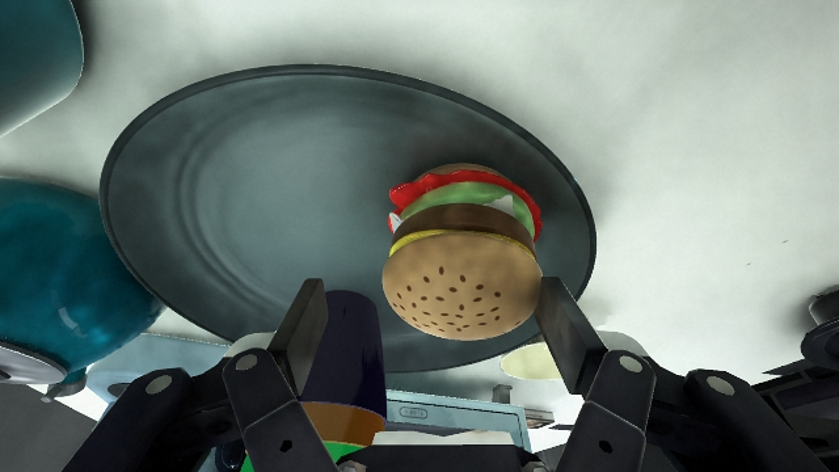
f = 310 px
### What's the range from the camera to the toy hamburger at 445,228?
119 mm or so.

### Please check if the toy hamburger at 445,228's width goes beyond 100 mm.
No

